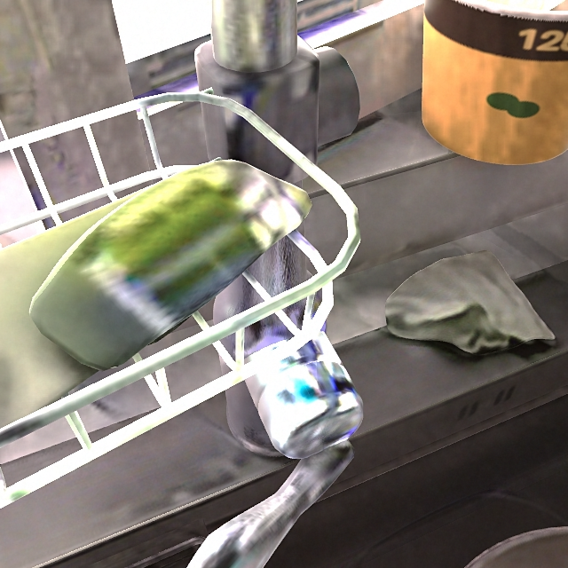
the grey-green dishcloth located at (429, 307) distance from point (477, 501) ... 24 centimeters
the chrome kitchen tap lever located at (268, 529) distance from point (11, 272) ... 14 centimeters
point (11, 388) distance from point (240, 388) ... 17 centimeters
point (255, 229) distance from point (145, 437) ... 23 centimeters
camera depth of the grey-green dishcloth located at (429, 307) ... 39 centimeters
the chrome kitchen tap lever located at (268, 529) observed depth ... 23 centimeters
